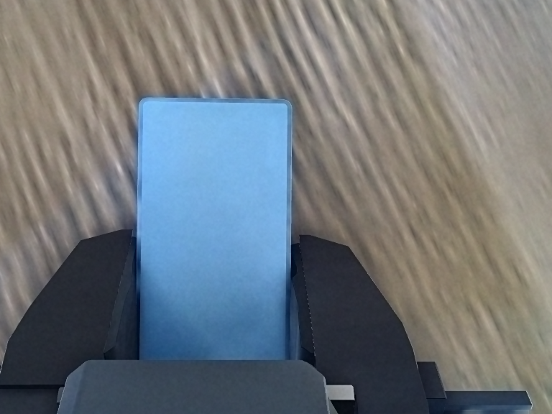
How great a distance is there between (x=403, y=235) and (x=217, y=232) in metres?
0.051

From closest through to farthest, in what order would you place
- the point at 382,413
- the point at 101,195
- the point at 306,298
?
the point at 382,413, the point at 306,298, the point at 101,195

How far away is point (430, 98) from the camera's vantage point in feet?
0.566

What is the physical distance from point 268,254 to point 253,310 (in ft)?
0.036

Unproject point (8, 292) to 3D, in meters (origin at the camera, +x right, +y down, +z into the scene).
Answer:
(-0.060, 0.019, 0.166)

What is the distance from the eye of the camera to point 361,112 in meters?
0.172

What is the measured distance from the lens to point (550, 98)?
6.85 inches

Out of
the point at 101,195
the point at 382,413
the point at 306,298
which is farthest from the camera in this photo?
the point at 101,195

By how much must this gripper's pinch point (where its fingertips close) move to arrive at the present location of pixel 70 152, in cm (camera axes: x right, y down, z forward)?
(-3.4, -2.6, 1.4)

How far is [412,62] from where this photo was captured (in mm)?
173

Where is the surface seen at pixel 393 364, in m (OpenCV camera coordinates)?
(0.018, 0.024, 0.113)

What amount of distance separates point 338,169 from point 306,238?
28mm

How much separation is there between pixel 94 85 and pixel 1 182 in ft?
0.101

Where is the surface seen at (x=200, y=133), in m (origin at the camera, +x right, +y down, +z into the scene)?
(-0.014, -0.014, 0.140)

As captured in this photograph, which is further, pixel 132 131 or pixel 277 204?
pixel 132 131

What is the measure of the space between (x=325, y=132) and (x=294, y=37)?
0.023m

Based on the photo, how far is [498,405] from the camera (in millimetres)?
118

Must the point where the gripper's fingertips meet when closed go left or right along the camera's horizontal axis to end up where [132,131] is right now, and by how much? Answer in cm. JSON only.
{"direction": "left", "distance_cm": 2.0}

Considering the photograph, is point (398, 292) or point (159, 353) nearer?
point (159, 353)

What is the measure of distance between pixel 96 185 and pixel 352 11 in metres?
0.071

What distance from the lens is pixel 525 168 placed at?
17.3 cm

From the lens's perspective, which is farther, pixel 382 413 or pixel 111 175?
pixel 111 175

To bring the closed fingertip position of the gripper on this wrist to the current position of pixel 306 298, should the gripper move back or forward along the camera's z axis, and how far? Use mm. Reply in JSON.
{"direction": "back", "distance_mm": 26}

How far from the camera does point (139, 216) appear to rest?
0.139 meters

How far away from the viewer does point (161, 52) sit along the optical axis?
170 mm

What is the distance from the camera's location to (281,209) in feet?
0.457

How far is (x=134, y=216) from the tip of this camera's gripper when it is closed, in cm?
2.7
